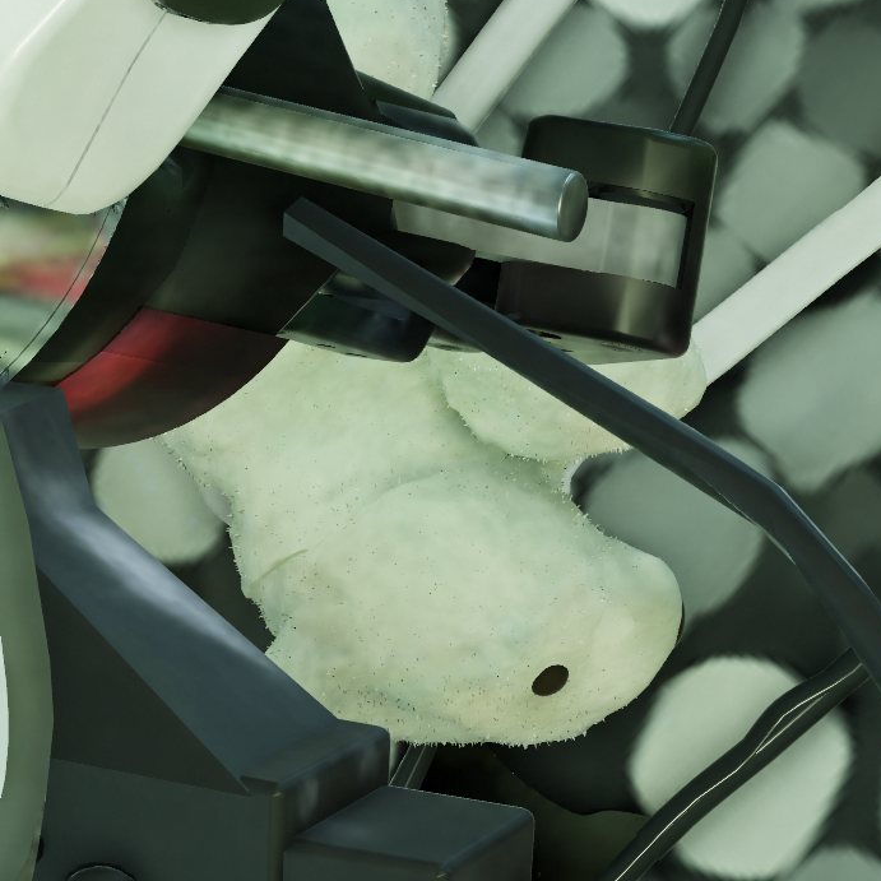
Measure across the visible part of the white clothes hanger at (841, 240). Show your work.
Physical size ≈ 1.2 cm
Endpoints: (824, 218), (860, 263)
Size in pixels = √((860 - 824)² + (263 - 218)²) = 58 px
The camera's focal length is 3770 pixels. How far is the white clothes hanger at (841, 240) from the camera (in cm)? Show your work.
Depth = focal length · physical size / size in pixels = 3770 · 1.2 / 58 = 78.0 cm
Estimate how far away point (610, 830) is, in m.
0.746
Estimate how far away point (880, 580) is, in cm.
75.3
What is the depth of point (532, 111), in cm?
77.3
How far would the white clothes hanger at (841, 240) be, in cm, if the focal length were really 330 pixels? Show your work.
Depth = focal length · physical size / size in pixels = 330 · 1.2 / 58 = 6.8 cm
